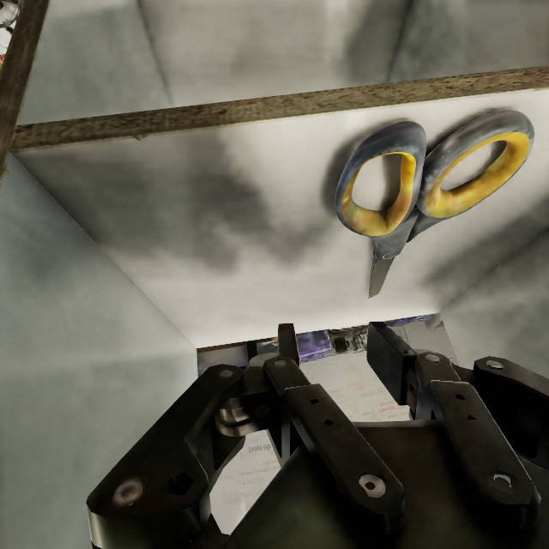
**Determine the left-right offset of the point at (246,211) from the fingertips. Measure in cm. Round it.**
Left by 4 centimetres.

**Lateral shift needed to align the end effector with the point at (57,71), in cm? Round it.**
Left by 13 centimetres.

**Is the point at (190,371) located at the right of the gripper, in this picture? (Y/N)**
N.

**What forward advance puts the fingertips level with the point at (246,211), in cm? Round it.**
2 centimetres.

**What is the projected distance from the fingertips to the point at (190,371) along the approach direction, in cm? Round it.**
16 centimetres.

